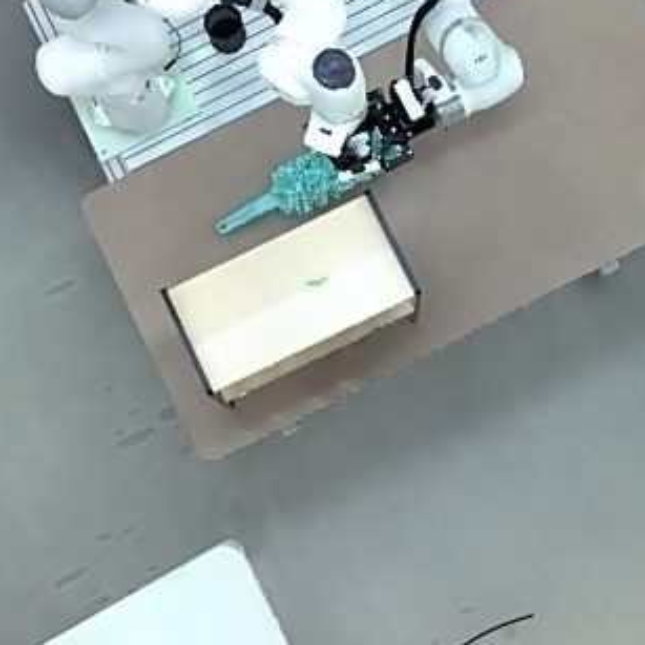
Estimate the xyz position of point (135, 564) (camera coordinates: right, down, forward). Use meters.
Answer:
(-0.480, 0.620, 3.556)

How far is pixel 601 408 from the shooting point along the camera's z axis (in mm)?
3543

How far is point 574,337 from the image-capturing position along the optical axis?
140.61 inches

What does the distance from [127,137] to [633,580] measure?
65.75 inches

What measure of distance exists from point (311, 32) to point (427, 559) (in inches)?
67.16

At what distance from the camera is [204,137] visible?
2.81 meters

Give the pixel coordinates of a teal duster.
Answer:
(288, 194)

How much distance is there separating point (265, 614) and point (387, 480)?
91.6 cm

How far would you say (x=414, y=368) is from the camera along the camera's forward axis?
11.757 ft

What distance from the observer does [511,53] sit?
2.50 meters

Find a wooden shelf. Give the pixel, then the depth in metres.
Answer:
[253,326], 2.405 metres

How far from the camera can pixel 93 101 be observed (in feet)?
9.49

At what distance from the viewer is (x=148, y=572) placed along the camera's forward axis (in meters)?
3.55

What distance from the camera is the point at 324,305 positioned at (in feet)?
7.88

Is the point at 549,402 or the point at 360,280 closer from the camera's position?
the point at 360,280

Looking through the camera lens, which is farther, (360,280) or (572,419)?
(572,419)

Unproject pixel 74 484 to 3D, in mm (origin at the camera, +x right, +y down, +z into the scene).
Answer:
(-644, 420, 3593)

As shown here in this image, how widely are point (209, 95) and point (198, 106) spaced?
0.03 metres
